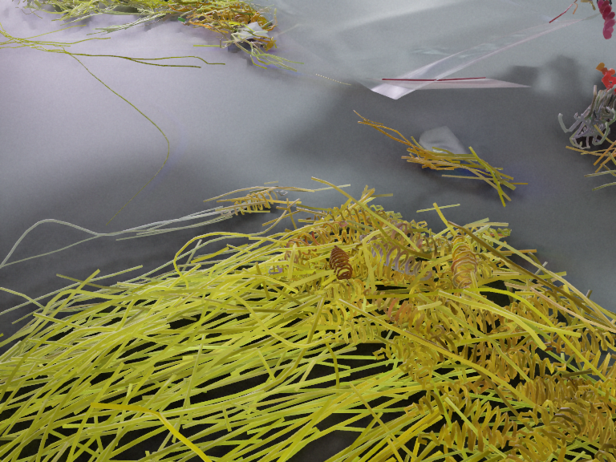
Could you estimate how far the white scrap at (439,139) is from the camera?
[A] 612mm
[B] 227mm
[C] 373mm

[C]

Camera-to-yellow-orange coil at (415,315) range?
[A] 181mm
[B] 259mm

[B]

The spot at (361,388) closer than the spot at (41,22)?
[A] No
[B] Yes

[B]

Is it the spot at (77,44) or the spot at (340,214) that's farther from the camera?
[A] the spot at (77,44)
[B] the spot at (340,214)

[A]

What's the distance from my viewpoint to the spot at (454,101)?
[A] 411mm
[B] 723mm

[A]

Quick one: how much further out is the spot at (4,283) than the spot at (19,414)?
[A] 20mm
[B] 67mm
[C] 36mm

[B]

